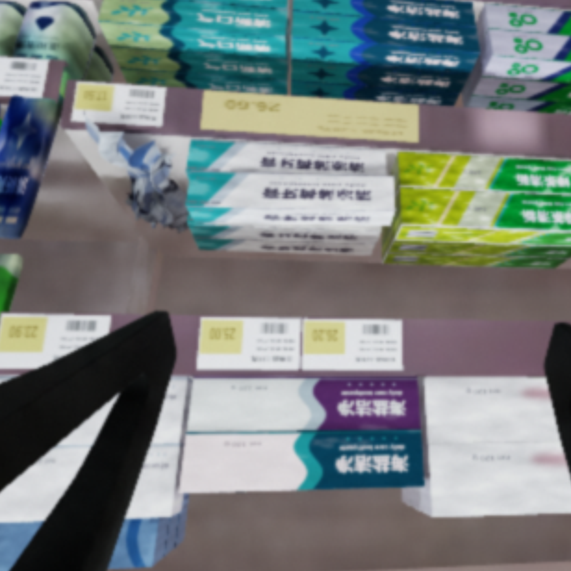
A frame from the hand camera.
How far apart are the dark blue pack seen at (38,130) and the point at (32,45) in real space, point to point? Measure in cm. No need to be exact.
=> 12 centimetres
How far is the dark blue pack seen at (38,130) from where the picture was taken? Measure in cm. No need to be exact.
=> 50 centimetres
Is the point at (32,45) nearer the camera than the point at (260,462) is?
=> No
How far from the camera would you say the point at (438,203) is? Measure in cm. No need to be exact.
=> 48 centimetres
Where along the depth axis is the point at (254,436), counting from the camera? Measure in cm. No need to be exact.
=> 42 centimetres
